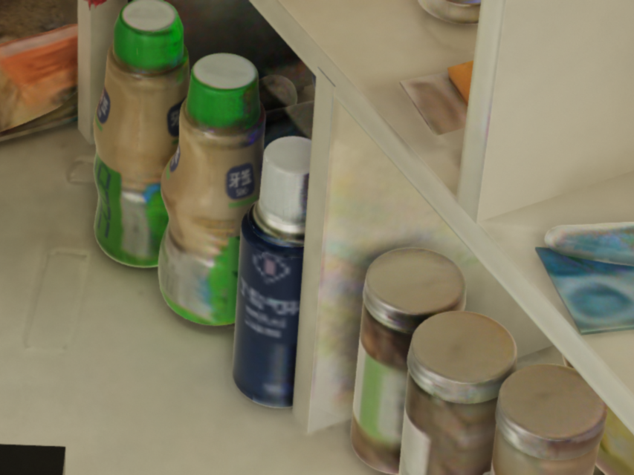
Depth estimate for the flat rectangular packet at column 432, row 94, please. Round it.
=> About 1.3 metres.
what is distance of the spot at column 525, row 293 to the camera
Round it.
=> About 1.2 metres.
What's the depth of the spot at column 502, row 232 in this frame? Round it.
=> About 1.2 metres.
What's the z-distance of the spot at column 175, row 165 from the camera? Round it.
=> About 1.5 metres.
The spot at column 394, row 54 and the spot at column 166, row 67: distance? Round it.
=> About 0.2 metres.
